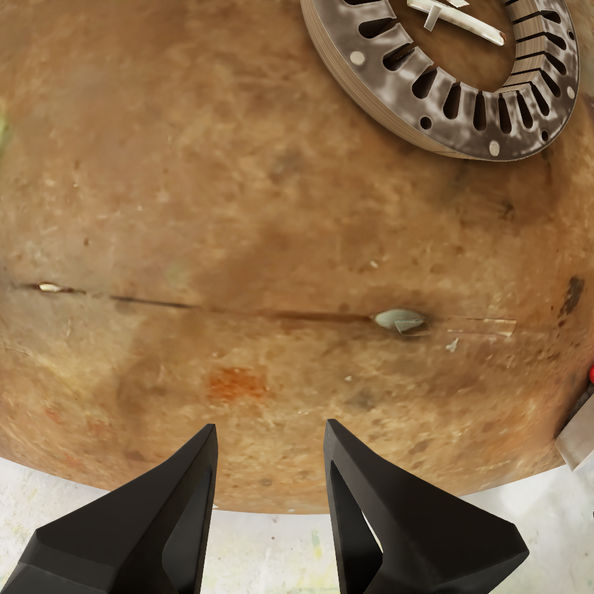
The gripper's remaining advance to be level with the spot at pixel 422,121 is 3.3 cm.
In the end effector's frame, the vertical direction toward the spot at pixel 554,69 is up.
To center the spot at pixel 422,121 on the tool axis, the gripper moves 5.8 cm right and 11.1 cm up.
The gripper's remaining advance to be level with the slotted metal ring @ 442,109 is 2.6 cm.
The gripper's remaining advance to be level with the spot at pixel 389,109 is 2.6 cm.
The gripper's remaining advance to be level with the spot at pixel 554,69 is 2.4 cm.
